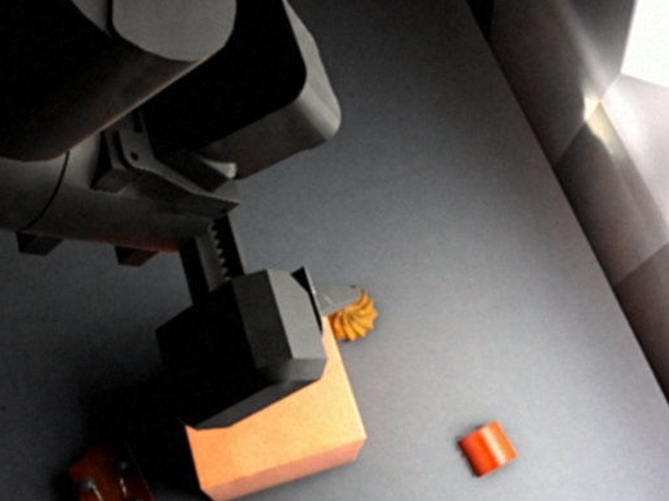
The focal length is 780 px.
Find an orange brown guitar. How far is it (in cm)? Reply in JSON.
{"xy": [107, 475], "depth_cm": 51.9}
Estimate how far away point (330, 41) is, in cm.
68.0
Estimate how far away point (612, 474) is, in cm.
55.5
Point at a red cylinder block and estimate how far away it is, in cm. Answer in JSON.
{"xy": [480, 450], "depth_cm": 54.4}
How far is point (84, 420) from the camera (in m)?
0.555
